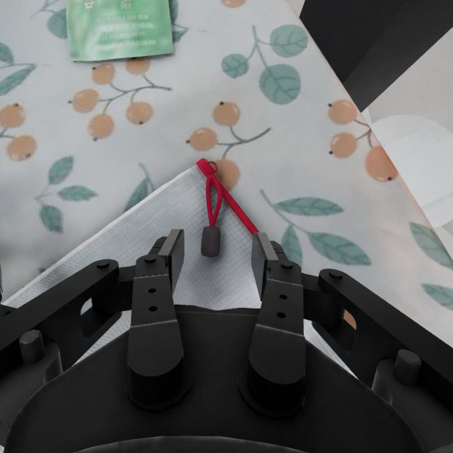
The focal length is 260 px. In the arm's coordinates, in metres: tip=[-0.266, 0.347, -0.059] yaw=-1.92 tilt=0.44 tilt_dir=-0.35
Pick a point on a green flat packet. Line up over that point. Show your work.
Green flat packet: pixel (115, 14)
Spot straight below the gripper: (217, 248)
Offset right in the image ≈ -0.089 m
Offset up in the image ≈ 0.182 m
Image right, in the arm's axes = (cos(yaw), sin(yaw)) = (cos(-1.92), sin(-1.92)) = (-0.342, -0.940)
Image up, in the arm's axes = (-sin(yaw), cos(yaw)) = (0.940, -0.342)
Move = offset right × image right + offset up × image up = -0.089 × (-0.342, -0.940) + 0.182 × (0.940, -0.342) = (0.202, 0.021) m
Goal = tip + move = (-0.266, 0.347) + (0.202, 0.021) = (-0.064, 0.368) m
Distance to move = √(0.202² + 0.021²) = 0.203 m
Lined up to begin with (within 0.02 m)? 0.203 ≥ 0.02, so no
